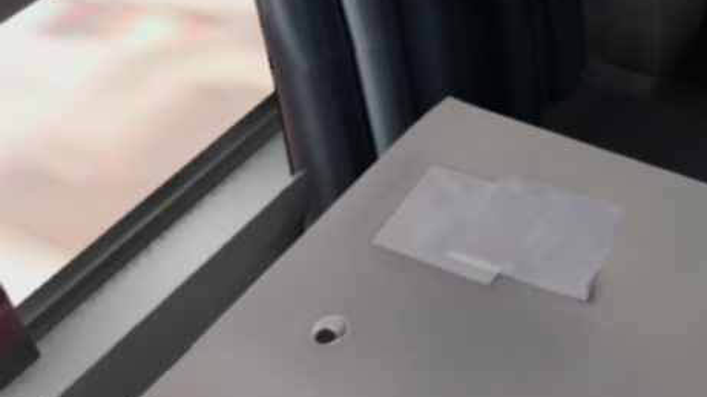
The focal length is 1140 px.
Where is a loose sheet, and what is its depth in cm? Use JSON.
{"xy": [569, 219], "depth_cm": 168.1}
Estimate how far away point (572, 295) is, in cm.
156.8
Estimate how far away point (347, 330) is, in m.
1.56
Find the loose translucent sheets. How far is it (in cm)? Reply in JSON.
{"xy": [447, 236], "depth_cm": 167.7}
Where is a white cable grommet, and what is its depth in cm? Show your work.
Position in the image: (327, 333)
Endpoints: (311, 330), (349, 330)
Size in pixels = 349 - 311 = 38 px
Physical size ≈ 5.3 cm
Depth = focal length × physical size / size in pixels = 1140 × 5.3 / 38 = 159.0 cm
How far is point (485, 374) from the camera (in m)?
1.48
